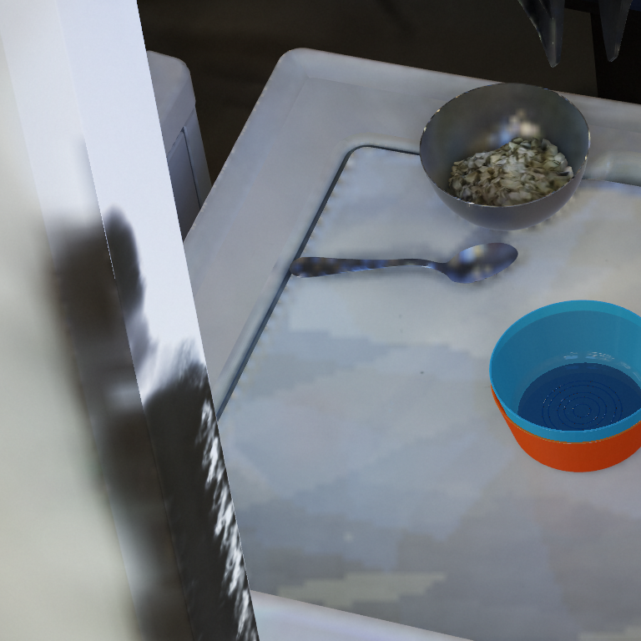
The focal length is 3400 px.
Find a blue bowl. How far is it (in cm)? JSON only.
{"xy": [568, 352], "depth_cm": 234.6}
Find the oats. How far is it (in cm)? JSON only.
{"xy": [549, 160], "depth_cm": 246.1}
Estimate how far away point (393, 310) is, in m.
2.412
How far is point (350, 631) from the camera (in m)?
1.991
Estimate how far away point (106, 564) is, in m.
1.481
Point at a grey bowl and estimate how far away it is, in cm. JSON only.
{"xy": [469, 127], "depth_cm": 247.4}
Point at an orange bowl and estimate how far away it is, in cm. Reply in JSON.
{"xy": [562, 452], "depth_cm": 226.6}
